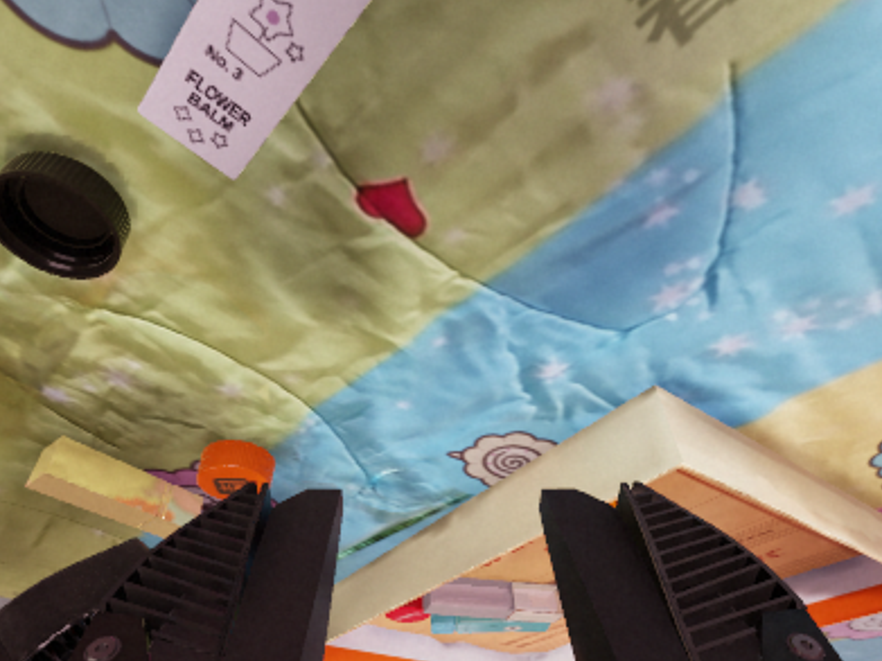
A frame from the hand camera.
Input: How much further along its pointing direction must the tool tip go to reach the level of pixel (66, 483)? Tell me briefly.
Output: Pixel (66, 483) is 5.5 cm ahead.
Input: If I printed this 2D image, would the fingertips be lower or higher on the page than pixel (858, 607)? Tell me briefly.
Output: In the 2D image, the fingertips appear higher than pixel (858, 607).
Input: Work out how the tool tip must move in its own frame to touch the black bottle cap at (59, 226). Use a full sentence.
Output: Move the gripper 10.2 cm left, 6.4 cm up and 2.9 cm forward.
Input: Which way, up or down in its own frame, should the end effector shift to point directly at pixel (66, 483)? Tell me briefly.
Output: Move the gripper down.
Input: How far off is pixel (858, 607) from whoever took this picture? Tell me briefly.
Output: About 31.4 cm from the camera.
